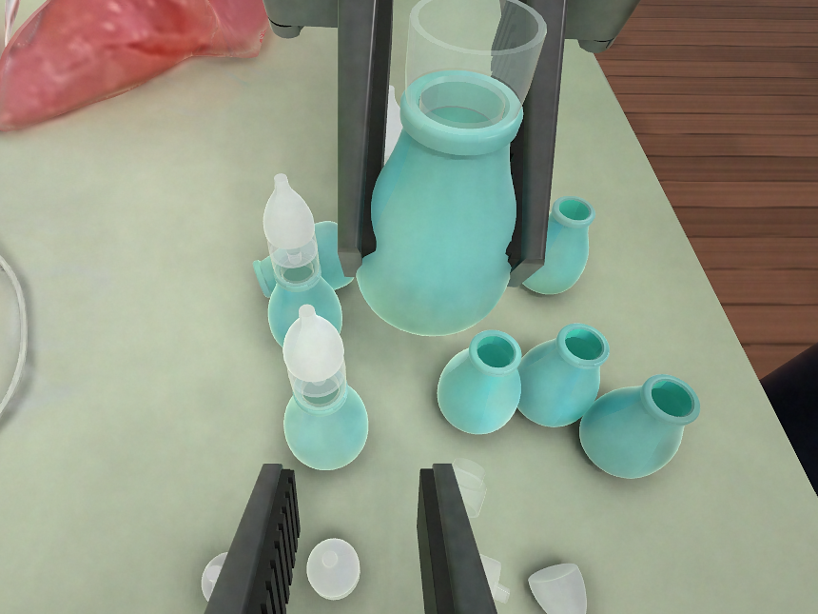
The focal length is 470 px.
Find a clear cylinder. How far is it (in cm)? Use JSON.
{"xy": [457, 36], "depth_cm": 8.0}
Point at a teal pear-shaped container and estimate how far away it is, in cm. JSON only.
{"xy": [550, 394], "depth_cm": 20.1}
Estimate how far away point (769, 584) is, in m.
0.191
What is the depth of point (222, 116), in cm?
35.6
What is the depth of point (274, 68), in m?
0.395
